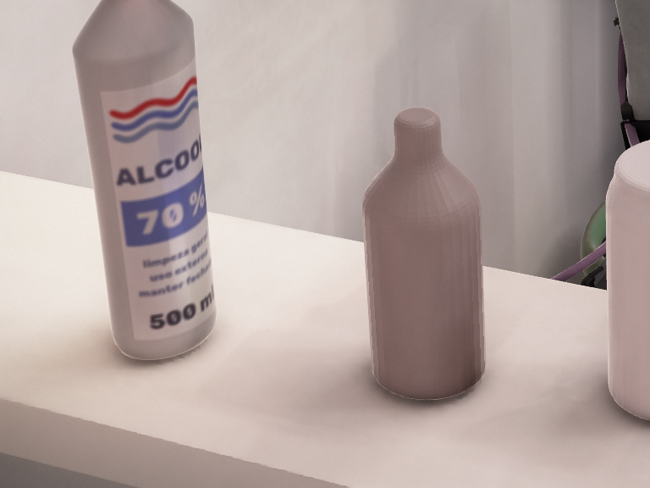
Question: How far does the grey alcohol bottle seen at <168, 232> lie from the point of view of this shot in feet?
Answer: ~4.7 feet.

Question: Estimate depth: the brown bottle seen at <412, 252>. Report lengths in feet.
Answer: ~4.5 feet.

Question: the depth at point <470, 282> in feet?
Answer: ~4.6 feet.

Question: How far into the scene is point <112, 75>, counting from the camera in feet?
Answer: ~4.5 feet.

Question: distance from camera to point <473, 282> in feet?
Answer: ~4.6 feet.

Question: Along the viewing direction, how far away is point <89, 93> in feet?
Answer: ~4.6 feet.

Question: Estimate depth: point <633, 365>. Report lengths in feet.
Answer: ~4.5 feet.

